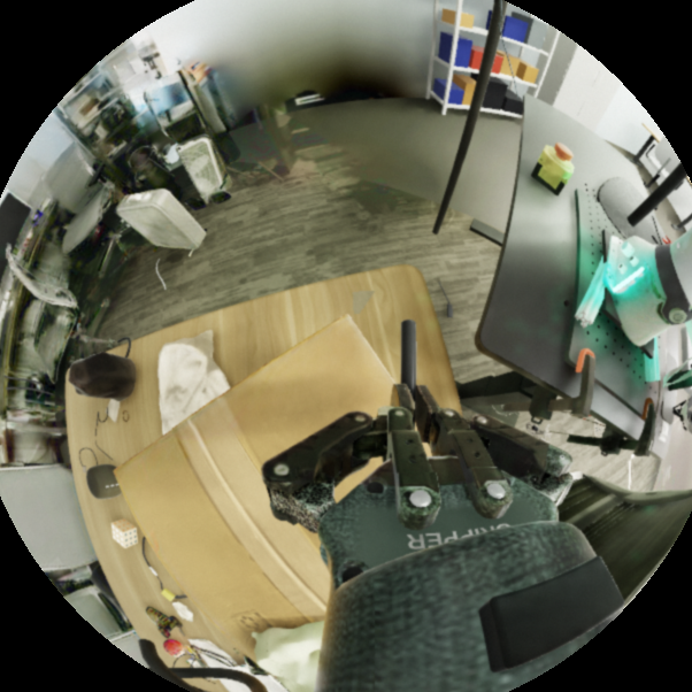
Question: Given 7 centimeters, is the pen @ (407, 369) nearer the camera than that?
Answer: No.

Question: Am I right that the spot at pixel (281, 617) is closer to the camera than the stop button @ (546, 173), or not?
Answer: Yes.

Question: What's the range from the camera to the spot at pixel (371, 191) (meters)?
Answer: 1.433 meters or so.

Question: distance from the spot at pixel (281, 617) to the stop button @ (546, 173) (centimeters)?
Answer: I get 82.5 centimeters.

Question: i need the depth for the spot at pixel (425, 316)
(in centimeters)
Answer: Estimated at 48.7 centimeters.

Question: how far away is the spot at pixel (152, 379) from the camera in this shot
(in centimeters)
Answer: Somewhere near 51.0 centimeters.

